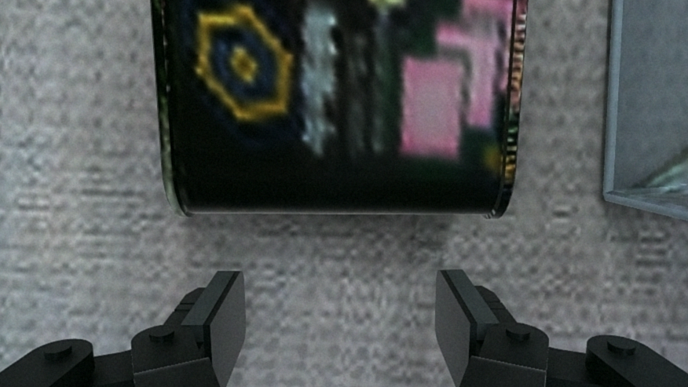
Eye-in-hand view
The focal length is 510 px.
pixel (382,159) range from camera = 12.7 centimeters
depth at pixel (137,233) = 18.5 centimeters
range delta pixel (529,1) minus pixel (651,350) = 6.7 centimeters
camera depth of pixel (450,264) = 18.7 centimeters
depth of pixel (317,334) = 19.3 centimeters
